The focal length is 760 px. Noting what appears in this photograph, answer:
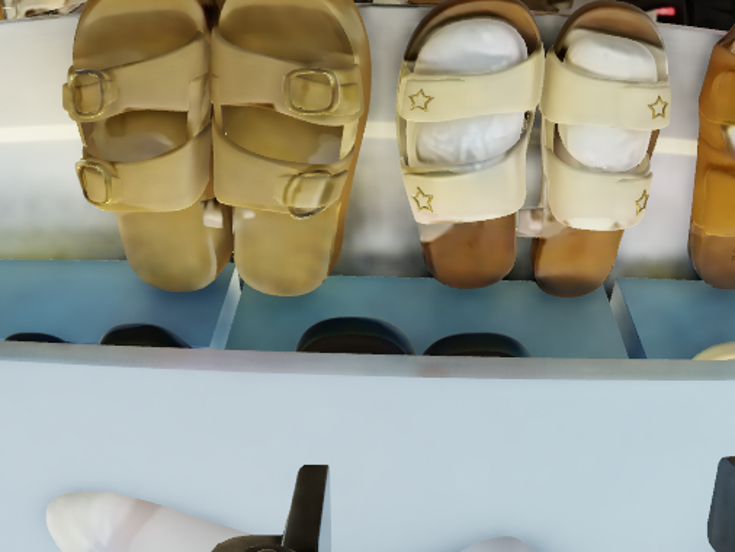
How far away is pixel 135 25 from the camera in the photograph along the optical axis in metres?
0.458

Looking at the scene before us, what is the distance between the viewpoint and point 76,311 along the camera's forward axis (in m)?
0.565

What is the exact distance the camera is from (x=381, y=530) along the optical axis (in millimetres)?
284

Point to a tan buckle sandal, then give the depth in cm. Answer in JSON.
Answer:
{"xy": [295, 34], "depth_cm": 46.3}

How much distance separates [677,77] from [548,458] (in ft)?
1.174

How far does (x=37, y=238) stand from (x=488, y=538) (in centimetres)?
48.8

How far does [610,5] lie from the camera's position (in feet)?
1.473

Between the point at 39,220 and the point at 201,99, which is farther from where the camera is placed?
the point at 39,220

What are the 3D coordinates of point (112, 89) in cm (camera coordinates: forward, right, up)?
(45.6, -16.2, 11.9)

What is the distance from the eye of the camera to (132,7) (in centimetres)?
44.9

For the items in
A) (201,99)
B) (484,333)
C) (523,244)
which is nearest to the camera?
(201,99)

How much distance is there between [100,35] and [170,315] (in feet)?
0.700

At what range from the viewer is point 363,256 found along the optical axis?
613mm

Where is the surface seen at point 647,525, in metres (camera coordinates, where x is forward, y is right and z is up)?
(0.279, 0.112, -0.100)

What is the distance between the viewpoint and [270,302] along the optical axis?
0.593 meters

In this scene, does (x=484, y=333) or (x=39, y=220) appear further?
(x=39, y=220)

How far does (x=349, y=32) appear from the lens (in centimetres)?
45.6

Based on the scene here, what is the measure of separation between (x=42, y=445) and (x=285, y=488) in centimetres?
9.3
